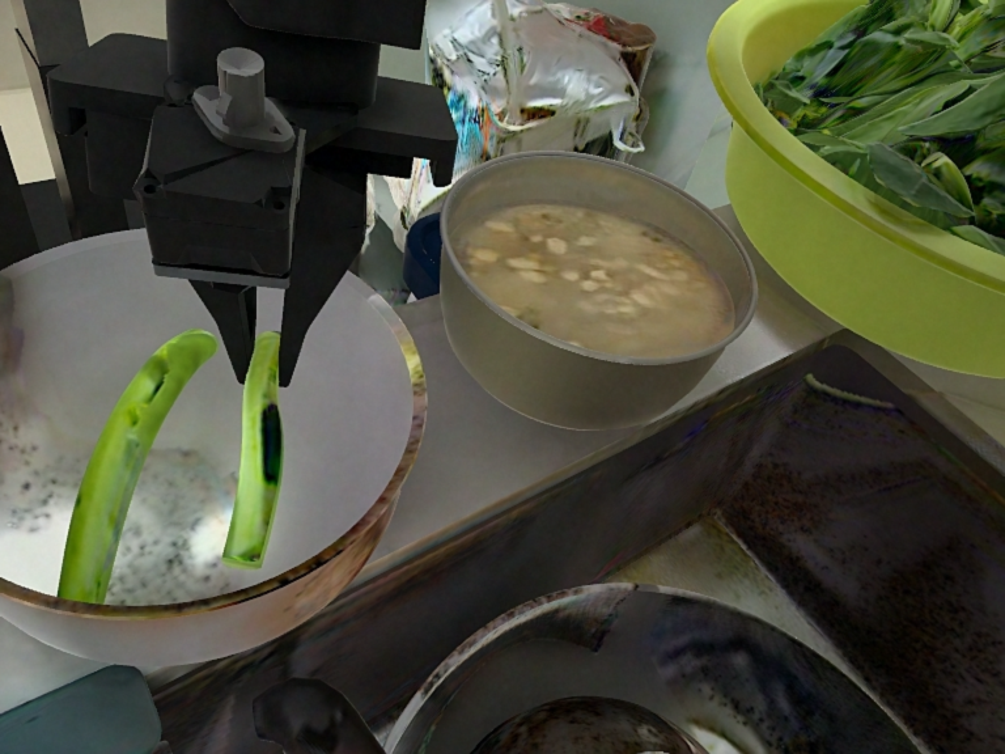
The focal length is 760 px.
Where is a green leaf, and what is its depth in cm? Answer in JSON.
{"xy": [895, 169], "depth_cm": 34.7}
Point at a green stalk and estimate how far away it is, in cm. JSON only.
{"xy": [268, 467], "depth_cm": 22.4}
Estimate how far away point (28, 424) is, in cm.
28.2
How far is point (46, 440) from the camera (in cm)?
28.6
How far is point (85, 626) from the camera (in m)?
0.200
